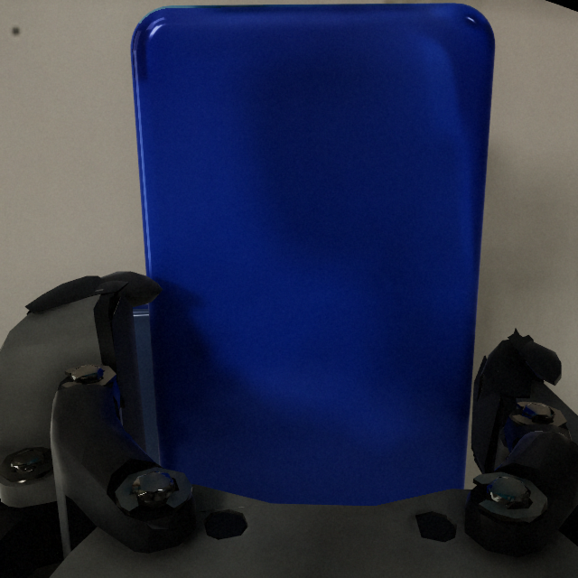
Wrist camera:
Are the camera and the spot at pixel [123, 431] separated by more than 5 cm?
Yes
I want the depth gap: how far behind the spot at pixel [284, 558] is the spot at pixel [317, 57], in centimeters?
About 5.9 cm
Please tell me the depth of the spot at pixel [325, 348] as seen from the camera. [centimeters]
About 15.1 cm
Does the spot at pixel [250, 141] sit beyond the 10 cm mark from the camera?
Yes
What's the camera depth reading for the spot at pixel [265, 489], in centimeters?
About 16.0 cm
